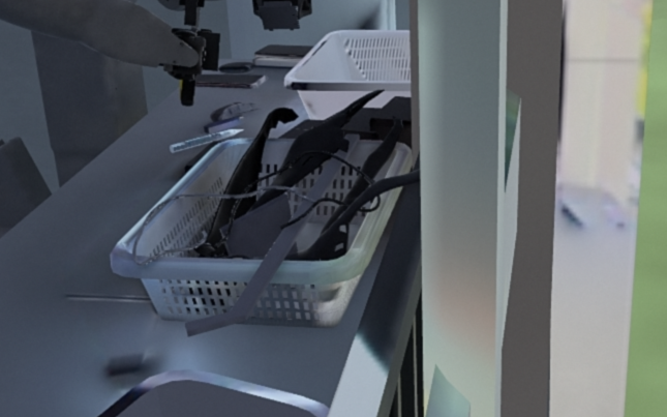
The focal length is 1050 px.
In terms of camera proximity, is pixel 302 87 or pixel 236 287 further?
pixel 302 87

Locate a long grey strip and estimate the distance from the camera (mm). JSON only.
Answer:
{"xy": [255, 284], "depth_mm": 1107}

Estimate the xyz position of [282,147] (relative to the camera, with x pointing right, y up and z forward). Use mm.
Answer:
(-75, 91, 1565)

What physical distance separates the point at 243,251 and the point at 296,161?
0.584ft

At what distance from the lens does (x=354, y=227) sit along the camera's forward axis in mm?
1542

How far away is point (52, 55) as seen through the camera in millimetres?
2123

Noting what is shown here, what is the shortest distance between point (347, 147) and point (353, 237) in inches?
5.19

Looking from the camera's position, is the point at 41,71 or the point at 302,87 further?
the point at 41,71

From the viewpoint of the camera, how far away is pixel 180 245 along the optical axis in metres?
1.382

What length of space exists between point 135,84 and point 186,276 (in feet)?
3.780

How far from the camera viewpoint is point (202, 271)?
1.179m

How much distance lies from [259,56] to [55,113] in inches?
18.27

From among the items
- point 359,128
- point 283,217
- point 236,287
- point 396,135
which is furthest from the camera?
point 359,128

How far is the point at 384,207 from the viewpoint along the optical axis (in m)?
1.309

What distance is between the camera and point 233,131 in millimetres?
1971

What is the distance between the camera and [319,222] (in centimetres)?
156.2

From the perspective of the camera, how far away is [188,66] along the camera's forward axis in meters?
1.665

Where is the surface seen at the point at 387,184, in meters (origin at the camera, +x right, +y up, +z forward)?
(0.061, 0.027, 1.191)
